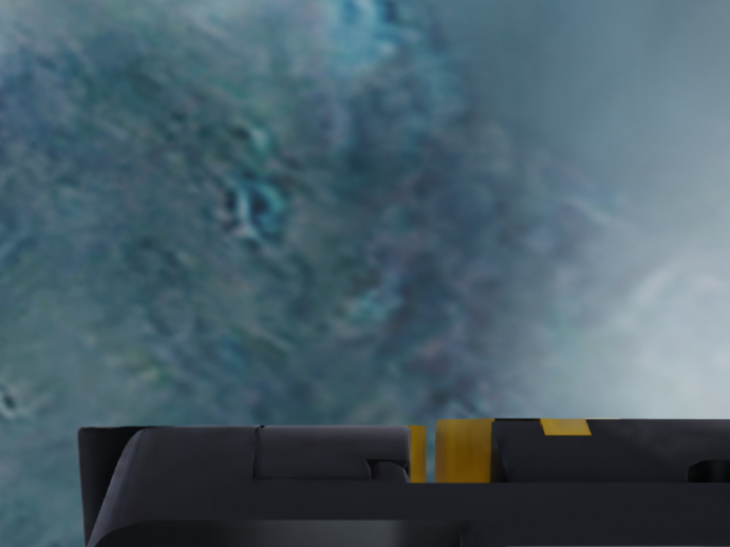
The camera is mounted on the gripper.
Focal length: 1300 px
- What depth does the camera see the spot at (405, 215) at (m)?
= 0.189
- Along the viewing direction, how far away is the spot at (623, 304) (m)?
= 0.189
- How far away does the spot at (306, 294) sit from the point where this was shot (m)?
= 0.193
- Camera distance of the spot at (721, 228) (m)?
= 0.185
- Looking at this photo, what's the depth of the spot at (6, 379) (m)?
= 0.199
- What is the distance between the spot at (306, 294) and the spot at (721, 228), measured point to point (m)?
= 0.061
